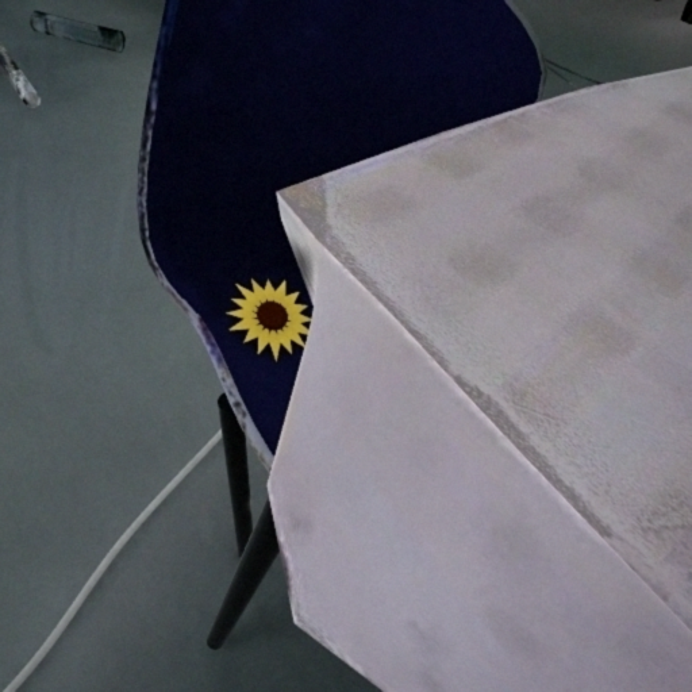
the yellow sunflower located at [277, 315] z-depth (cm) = 71
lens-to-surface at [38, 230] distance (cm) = 153
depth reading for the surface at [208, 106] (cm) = 65
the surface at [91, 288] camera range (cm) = 142
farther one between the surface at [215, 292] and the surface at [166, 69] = surface at [215, 292]
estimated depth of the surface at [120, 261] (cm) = 149
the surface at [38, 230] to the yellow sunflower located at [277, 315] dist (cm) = 107
